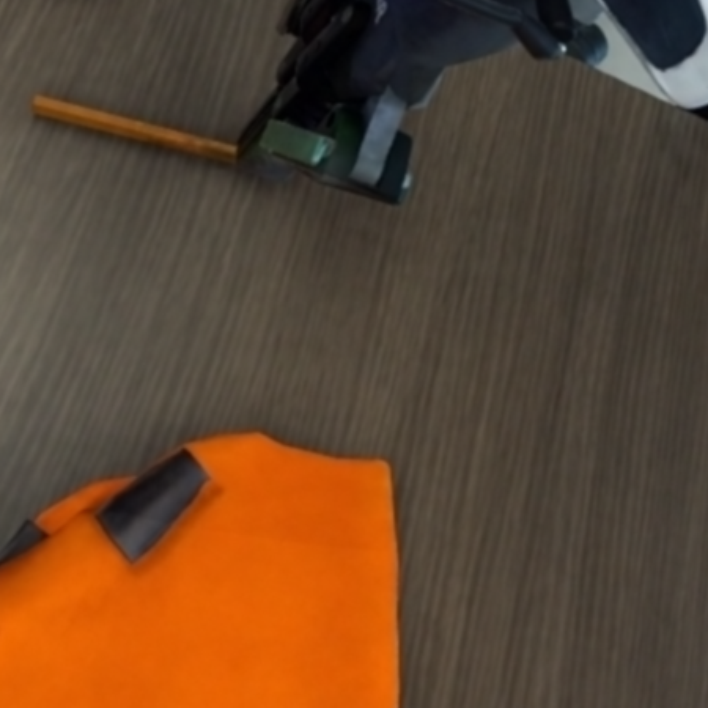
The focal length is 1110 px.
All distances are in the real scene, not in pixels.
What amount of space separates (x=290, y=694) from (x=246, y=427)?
10.8 cm

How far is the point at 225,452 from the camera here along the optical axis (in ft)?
1.24

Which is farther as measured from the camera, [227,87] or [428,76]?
[227,87]

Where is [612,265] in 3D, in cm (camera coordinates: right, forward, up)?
(11.6, 48.7, 4.0)

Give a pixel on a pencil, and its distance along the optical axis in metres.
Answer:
(117,121), 0.424 metres

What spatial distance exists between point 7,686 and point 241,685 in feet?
0.22

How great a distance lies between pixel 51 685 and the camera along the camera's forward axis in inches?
12.73

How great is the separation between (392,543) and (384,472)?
28mm

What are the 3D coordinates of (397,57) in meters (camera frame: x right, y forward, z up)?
(0.013, 0.326, 0.088)

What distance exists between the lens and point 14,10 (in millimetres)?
432

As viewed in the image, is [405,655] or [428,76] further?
[405,655]

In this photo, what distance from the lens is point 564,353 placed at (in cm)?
46.6

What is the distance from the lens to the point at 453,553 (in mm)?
424

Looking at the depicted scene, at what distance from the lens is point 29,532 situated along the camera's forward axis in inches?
13.32

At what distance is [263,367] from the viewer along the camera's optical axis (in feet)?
1.38

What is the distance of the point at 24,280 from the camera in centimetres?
40.3

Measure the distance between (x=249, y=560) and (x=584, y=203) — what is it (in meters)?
0.24

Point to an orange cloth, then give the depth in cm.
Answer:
(150, 693), 33.1 cm
